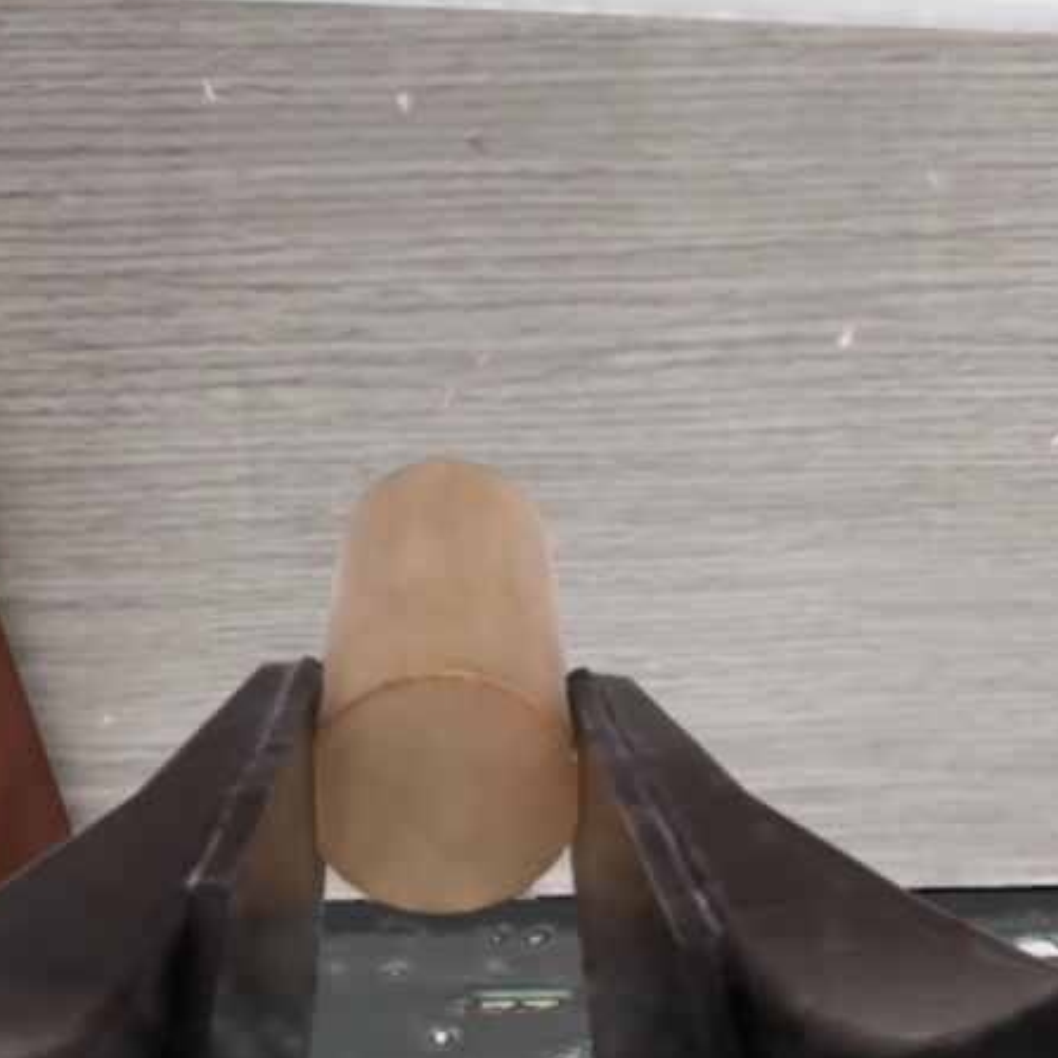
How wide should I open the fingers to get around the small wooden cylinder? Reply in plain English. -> A gripper closing on the small wooden cylinder needs an opening of about 21 millimetres.
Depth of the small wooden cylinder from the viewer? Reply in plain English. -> Relative to the camera, the small wooden cylinder sits at a depth of 131 millimetres.
